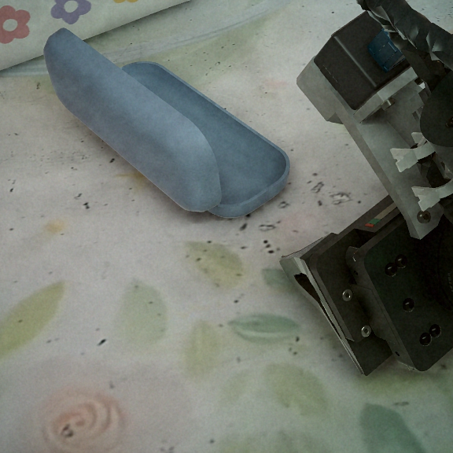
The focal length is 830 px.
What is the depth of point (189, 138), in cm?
42.6
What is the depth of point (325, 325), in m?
0.43
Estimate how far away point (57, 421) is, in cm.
41.1
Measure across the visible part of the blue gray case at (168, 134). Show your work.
True size ~ 16.5 cm
Endpoints: (44, 46), (265, 202)
Size in pixels = sqrt((265 - 44)**2 + (202 - 46)**2) = 271 px
